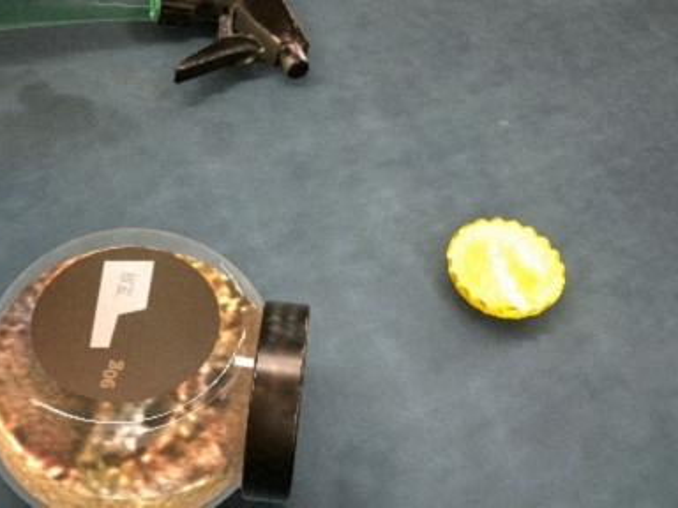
depth of the spot at pixel column 78, row 138 (cm) = 39
less depth (the spot at pixel column 52, row 32 vs the yellow scalloped disc at pixel column 511, row 288) = yellow scalloped disc at pixel column 511, row 288
straight-line distance the yellow scalloped disc at pixel column 511, row 288 to the spot at pixel column 403, row 364 (cm) = 6
distance from camera to the spot at pixel column 163, row 304 (cm) = 26
the spot at pixel column 491, row 369 depth estimate (cm) = 34
the spot at pixel column 403, row 364 camera distance (cm) = 34
the spot at pixel column 265, row 404 depth estimate (cm) = 25
the spot at pixel column 288, row 36 depth estimate (cm) = 43
